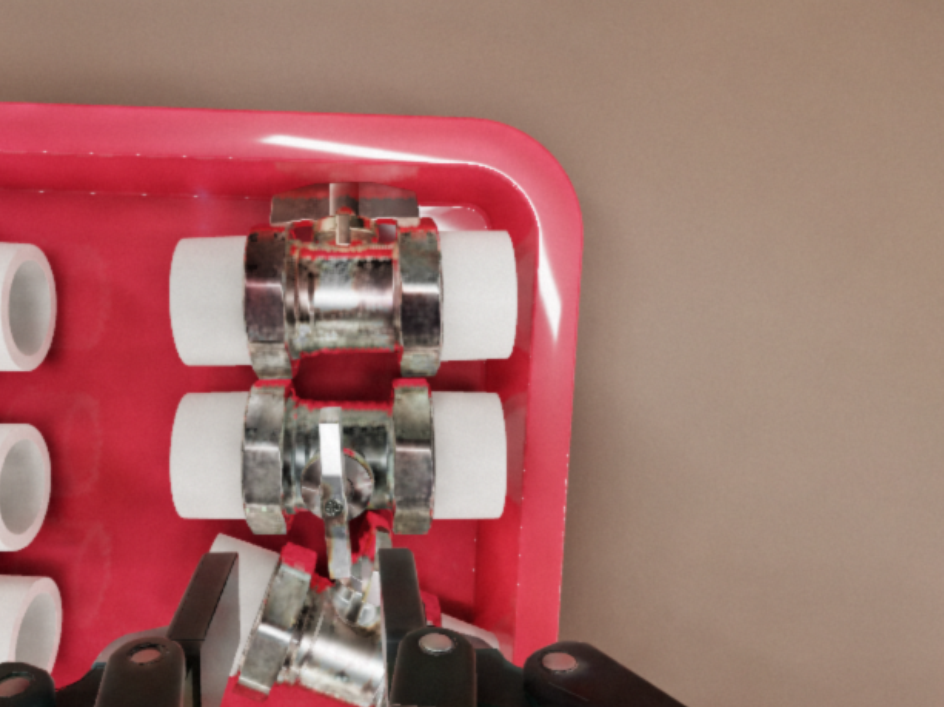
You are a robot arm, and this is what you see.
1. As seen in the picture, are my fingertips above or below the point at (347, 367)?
Below
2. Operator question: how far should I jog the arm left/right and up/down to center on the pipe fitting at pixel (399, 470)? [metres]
0.022m right, 0.010m up
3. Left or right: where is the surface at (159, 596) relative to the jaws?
Left
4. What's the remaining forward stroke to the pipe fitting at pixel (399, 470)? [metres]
0.060m
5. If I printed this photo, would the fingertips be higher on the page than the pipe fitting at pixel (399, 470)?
No
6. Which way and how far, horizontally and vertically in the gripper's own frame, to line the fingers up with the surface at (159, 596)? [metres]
0.063m left, 0.052m down
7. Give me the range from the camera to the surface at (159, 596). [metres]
0.273m
